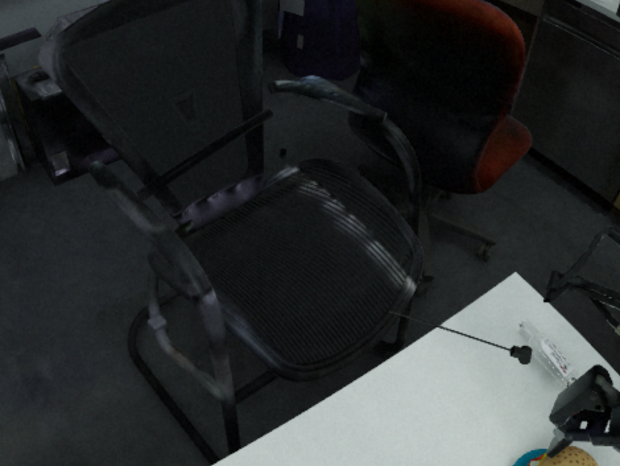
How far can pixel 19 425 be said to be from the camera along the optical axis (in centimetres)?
111.6

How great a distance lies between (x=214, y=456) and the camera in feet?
3.676

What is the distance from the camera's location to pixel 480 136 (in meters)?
1.268

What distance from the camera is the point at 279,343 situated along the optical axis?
85.9 centimetres

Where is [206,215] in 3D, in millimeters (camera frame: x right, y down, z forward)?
(-225, -39, 1089)

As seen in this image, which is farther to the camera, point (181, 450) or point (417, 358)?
point (181, 450)

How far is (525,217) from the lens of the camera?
2.006 meters

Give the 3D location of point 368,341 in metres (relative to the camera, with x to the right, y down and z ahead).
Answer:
(0.117, 0.206, 0.960)

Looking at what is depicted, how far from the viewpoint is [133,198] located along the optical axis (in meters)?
0.761

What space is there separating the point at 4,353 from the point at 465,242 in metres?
1.625

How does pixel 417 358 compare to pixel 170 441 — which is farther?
pixel 170 441

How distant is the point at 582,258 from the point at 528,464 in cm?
23.6

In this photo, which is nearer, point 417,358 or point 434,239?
point 417,358

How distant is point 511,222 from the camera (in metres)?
1.965

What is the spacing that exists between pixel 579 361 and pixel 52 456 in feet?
3.928

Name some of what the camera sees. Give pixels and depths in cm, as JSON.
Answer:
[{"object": "orange chair", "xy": [470, 78], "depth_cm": 118.6}, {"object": "black office chair", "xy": [362, 258], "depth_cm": 105.5}]

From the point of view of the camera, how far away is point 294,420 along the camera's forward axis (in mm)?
452

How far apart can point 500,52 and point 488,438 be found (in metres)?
0.932
